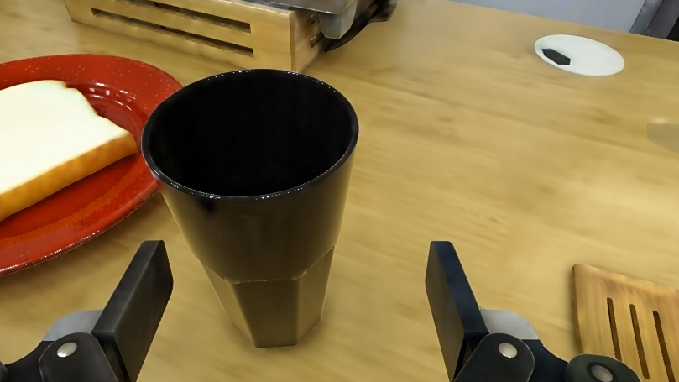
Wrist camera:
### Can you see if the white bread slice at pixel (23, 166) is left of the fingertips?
Yes.

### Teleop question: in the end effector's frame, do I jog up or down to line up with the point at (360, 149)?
To aim directly at the point at (360, 149), the end effector must shift, in its own frame, down.

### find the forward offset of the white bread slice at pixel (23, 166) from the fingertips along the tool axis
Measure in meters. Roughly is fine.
Looks like 0.13 m.

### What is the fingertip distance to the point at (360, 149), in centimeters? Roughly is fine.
I estimate 20 cm.

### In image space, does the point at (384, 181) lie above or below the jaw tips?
The point at (384, 181) appears above the jaw tips in the frame.

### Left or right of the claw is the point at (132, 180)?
Left, that's it.

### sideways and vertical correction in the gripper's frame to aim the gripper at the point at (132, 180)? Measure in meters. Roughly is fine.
Move the gripper 0.12 m left and 0.05 m down.

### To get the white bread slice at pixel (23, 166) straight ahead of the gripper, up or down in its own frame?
Move down.

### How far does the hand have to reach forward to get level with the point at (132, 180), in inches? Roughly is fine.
Around 5 in forward.

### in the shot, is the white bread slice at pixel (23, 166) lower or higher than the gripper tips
In the shot, the white bread slice at pixel (23, 166) appears higher than the gripper tips.

